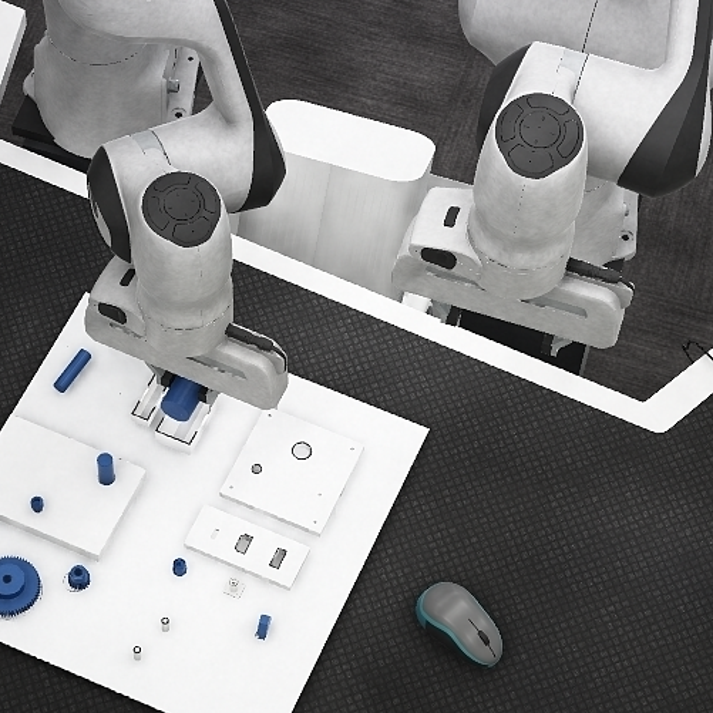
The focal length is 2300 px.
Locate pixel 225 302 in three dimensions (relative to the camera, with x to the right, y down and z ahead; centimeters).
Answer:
(-11.9, -4.9, 208.0)

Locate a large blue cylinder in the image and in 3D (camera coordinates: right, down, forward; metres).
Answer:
[178,402], at (-0.171, 0.044, 2.209)

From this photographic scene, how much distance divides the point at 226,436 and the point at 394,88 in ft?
4.330

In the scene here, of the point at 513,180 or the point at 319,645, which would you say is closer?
the point at 513,180

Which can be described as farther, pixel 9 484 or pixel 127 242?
pixel 9 484

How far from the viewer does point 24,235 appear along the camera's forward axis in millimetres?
2412

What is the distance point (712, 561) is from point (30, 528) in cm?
66.4

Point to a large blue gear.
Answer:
(19,589)

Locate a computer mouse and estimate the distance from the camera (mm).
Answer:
(478, 648), 2161 mm

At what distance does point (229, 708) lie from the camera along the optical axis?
2.133 m

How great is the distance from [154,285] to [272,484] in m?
0.307

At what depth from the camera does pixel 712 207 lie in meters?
3.410

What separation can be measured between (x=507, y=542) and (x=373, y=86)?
4.566ft

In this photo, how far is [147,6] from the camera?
1.911m

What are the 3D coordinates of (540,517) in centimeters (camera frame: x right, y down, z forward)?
(18.1, 15.9, 226.4)

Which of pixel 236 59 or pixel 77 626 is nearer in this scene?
pixel 236 59

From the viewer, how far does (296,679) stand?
7.058ft

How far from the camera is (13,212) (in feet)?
7.962

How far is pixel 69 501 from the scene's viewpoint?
2.223 m

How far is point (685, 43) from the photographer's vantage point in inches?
72.59
